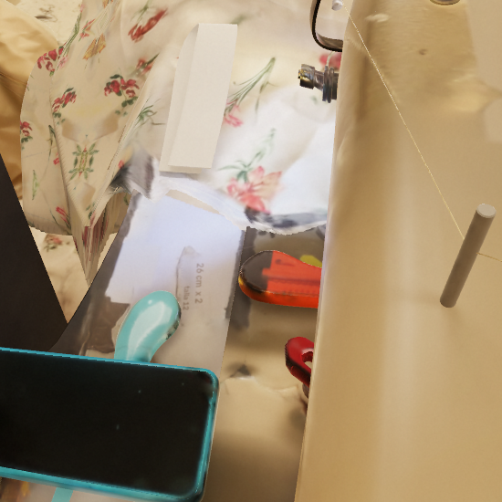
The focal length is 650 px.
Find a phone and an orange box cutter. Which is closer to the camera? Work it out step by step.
Phone: pixel (76, 402), depth ≈ 39.5 cm
Orange box cutter: pixel (267, 283), depth ≈ 45.5 cm
Compare the depths: 39.5 < 45.5
Answer: phone
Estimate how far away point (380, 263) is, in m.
0.203
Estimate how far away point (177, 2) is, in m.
0.679
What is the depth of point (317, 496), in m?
0.170
